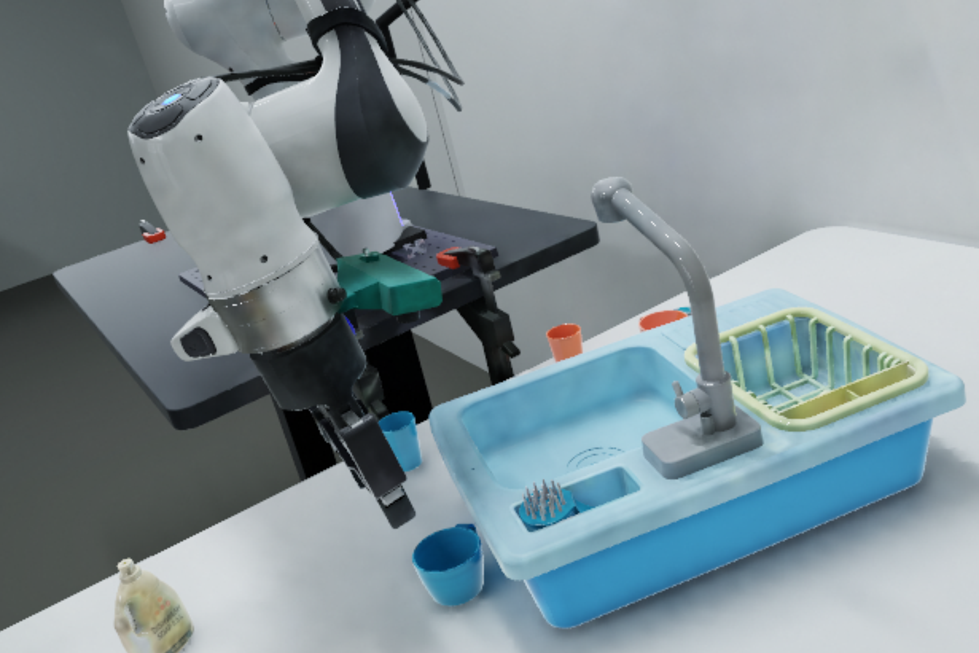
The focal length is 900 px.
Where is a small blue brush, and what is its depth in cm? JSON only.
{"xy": [546, 512], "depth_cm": 65.5}
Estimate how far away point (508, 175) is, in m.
2.088
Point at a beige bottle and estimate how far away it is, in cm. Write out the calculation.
Position in the image: (169, 628)
Edges: (114, 627), (178, 595)
Size in pixels = √((178 - 114)² + (627 - 595)²) = 72 px
Real size ≈ 5.7 cm
Distance from the camera = focal length × real size / size in pixels = 900 × 5.7 / 72 = 71.2 cm
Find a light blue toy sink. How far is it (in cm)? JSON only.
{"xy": [602, 427], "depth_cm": 86.3}
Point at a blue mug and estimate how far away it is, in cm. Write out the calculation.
Position in the image: (438, 561)
Edges: (439, 530), (463, 603)
Size in pixels = √((463 - 439)² + (603 - 530)²) = 77 px
Real size ≈ 6.5 cm
Distance from the camera = focal length × real size / size in pixels = 900 × 6.5 / 77 = 76.0 cm
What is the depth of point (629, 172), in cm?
169.7
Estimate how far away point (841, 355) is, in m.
0.829
